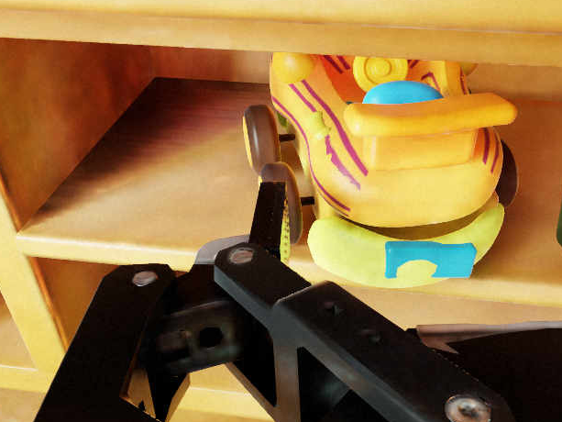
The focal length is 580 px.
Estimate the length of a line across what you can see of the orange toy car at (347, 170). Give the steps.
Physical span ≈ 10.0 cm
Endpoints: (250, 165), (518, 179)
Apparent span = sqrt((518 - 250)^2 + (179 - 165)^2) = 268 px
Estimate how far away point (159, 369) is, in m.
0.113
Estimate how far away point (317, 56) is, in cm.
20.0
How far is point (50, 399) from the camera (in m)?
0.083
